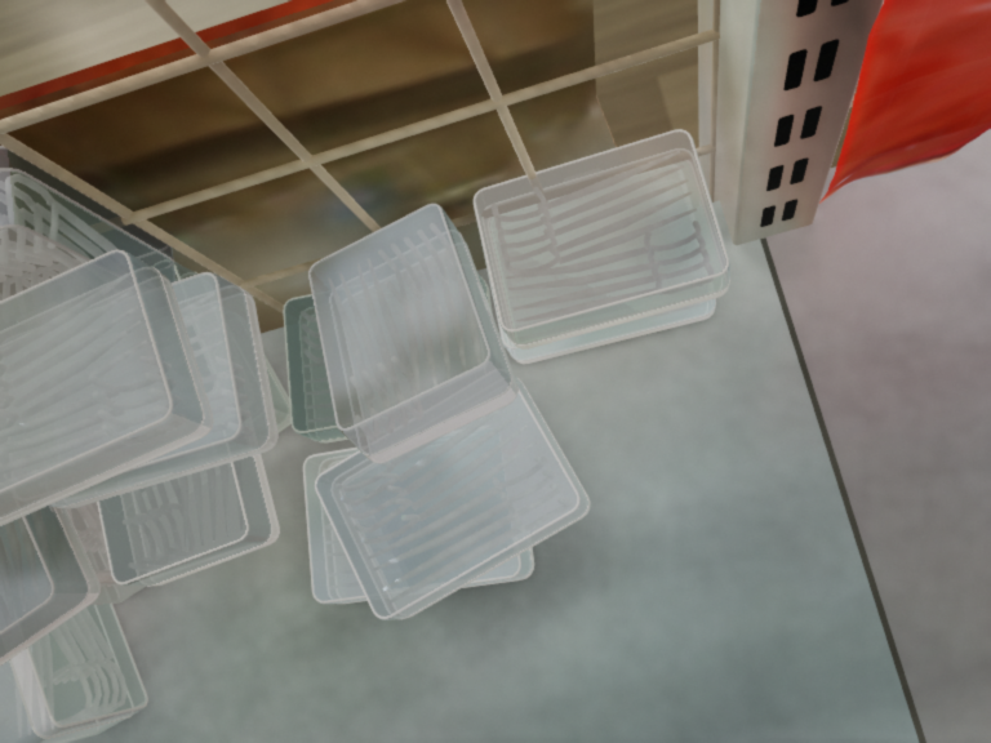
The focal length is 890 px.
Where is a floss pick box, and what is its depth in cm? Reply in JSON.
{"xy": [577, 252], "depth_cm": 30.7}
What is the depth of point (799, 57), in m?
0.22
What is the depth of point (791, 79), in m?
0.23
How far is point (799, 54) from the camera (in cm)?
22.1
